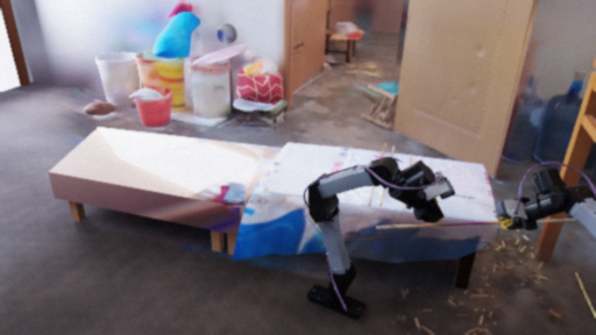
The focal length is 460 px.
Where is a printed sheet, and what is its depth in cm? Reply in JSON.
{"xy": [289, 226], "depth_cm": 162.0}
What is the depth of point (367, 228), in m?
1.58
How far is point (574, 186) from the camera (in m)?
1.24
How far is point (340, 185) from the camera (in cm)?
135.2
